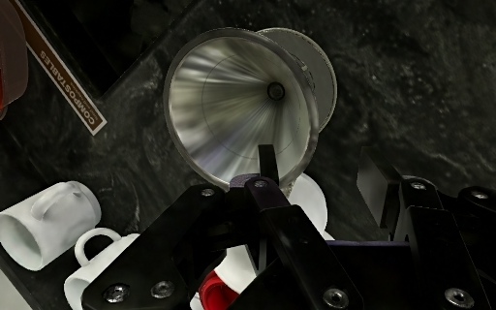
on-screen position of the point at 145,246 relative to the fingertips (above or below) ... below
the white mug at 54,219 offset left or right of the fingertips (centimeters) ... left by 25.4
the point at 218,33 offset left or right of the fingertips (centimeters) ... left by 5.2
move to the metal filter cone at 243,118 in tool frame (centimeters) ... left by 3.8, then down by 1.6, then forward by 11.2
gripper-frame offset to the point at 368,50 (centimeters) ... right by 5.2, then up by 3.7, then forward by 10.8
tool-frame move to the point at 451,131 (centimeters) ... right by 11.0, then down by 1.5, then forward by 8.3
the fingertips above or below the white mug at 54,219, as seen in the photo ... above
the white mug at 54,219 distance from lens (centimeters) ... 40.1
